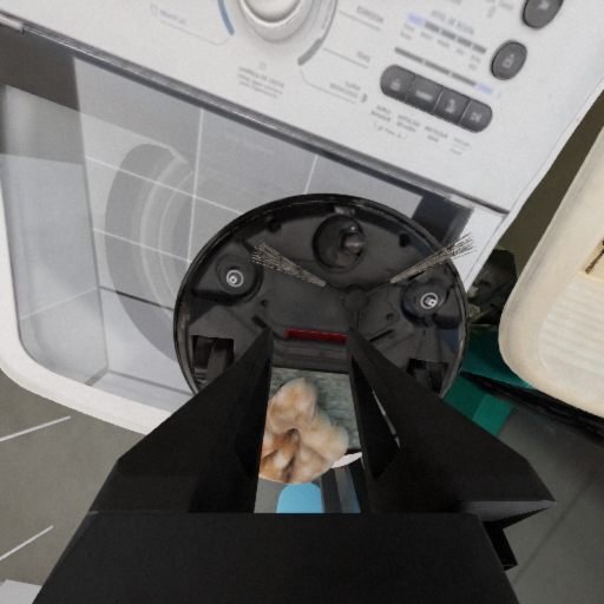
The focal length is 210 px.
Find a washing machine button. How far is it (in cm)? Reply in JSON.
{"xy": [398, 87], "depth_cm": 18.5}
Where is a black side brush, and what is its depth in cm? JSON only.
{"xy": [359, 303], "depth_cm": 17.6}
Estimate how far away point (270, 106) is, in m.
0.197
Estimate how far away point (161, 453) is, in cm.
4.4
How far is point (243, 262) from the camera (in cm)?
18.2
